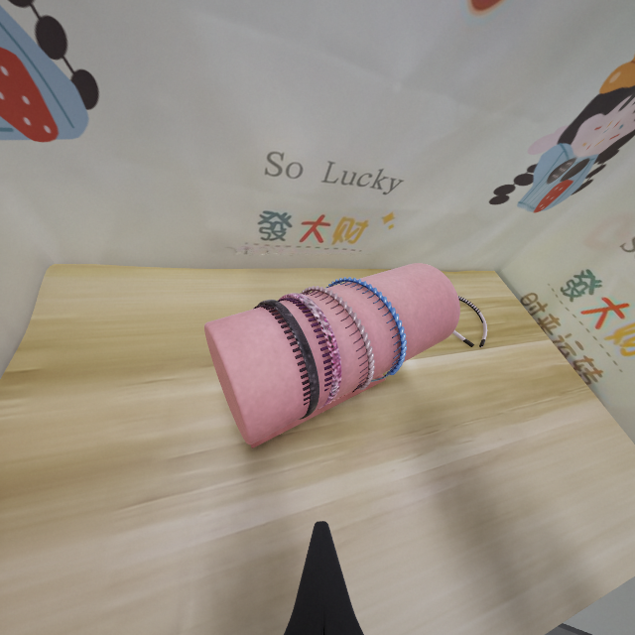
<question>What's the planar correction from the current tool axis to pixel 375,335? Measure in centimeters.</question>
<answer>The in-plane displacement from the gripper axis to pixel 375,335 amounts to 5.4 centimeters right and 2.3 centimeters up.</answer>
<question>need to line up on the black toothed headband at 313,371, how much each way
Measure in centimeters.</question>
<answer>Shift it 0.5 centimeters left and 0.9 centimeters up.</answer>
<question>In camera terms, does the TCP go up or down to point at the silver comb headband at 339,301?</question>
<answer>The answer is up.</answer>
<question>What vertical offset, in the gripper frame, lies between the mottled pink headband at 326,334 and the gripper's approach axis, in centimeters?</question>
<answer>Should be 3.4 centimeters up.</answer>
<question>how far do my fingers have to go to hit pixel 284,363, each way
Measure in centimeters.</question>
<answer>The move is 2.7 centimeters left, 1.7 centimeters up and 10.9 centimeters forward.</answer>
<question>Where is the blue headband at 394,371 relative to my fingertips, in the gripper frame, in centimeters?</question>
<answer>The hand-frame displacement from the fingertips to the blue headband at 394,371 is 8.1 centimeters right, 2.4 centimeters down and 17.5 centimeters forward.</answer>
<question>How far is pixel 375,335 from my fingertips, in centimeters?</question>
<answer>About 16.6 centimeters from pixel 375,335.</answer>
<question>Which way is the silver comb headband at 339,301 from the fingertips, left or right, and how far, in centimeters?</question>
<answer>Approximately 1.9 centimeters right.</answer>
